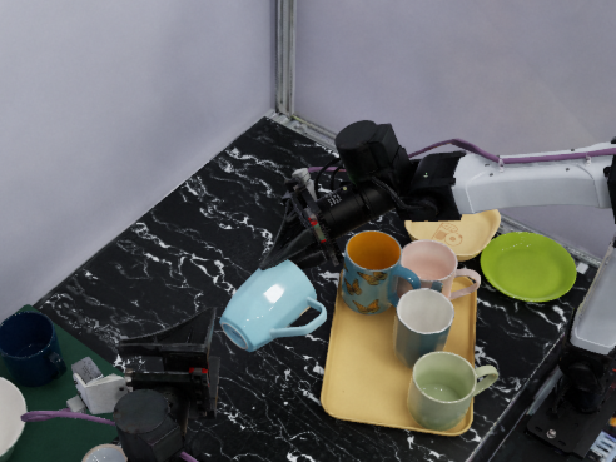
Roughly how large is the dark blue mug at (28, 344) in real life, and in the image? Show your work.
Actual size ≈ 11.9 cm
Opposite edges: (16, 313), (45, 385)
Size in pixels = √((45 − 16)² + (385 − 313)²) = 78 px
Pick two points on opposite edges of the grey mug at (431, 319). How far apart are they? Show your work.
Actual size ≈ 9.9 cm
Opposite edges: (393, 338), (454, 309)
Size in pixels = √((454 − 393)² + (338 − 309)²) = 68 px
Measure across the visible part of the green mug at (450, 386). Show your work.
Actual size ≈ 11.1 cm
Opposite edges: (436, 430), (460, 357)
Size in pixels = √((460 − 436)² + (430 − 357)²) = 77 px
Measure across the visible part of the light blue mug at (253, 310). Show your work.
Actual size ≈ 12.9 cm
Opposite edges: (219, 321), (315, 291)
Size in pixels = √((315 − 219)² + (321 − 291)²) = 101 px
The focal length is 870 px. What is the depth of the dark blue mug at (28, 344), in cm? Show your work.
Depth = focal length × actual size ÷ size in pixels = 870 × 11.9 ÷ 78 = 132.7 cm
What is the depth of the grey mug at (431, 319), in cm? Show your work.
Depth = focal length × actual size ÷ size in pixels = 870 × 9.9 ÷ 68 = 126.7 cm
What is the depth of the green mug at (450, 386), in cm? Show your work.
Depth = focal length × actual size ÷ size in pixels = 870 × 11.1 ÷ 77 = 125.4 cm
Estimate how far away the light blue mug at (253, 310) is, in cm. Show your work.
Depth = focal length × actual size ÷ size in pixels = 870 × 12.9 ÷ 101 = 111.1 cm
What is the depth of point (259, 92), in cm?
177.5
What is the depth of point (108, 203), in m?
1.549
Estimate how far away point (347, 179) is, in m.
1.614
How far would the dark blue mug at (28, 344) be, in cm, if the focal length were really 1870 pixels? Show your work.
Depth = focal length × actual size ÷ size in pixels = 1870 × 11.9 ÷ 78 = 285.3 cm
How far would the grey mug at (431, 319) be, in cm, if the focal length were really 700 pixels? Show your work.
Depth = focal length × actual size ÷ size in pixels = 700 × 9.9 ÷ 68 = 101.9 cm
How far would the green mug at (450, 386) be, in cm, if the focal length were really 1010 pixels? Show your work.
Depth = focal length × actual size ÷ size in pixels = 1010 × 11.1 ÷ 77 = 145.6 cm
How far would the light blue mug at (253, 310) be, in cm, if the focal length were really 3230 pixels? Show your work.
Depth = focal length × actual size ÷ size in pixels = 3230 × 12.9 ÷ 101 = 412.5 cm
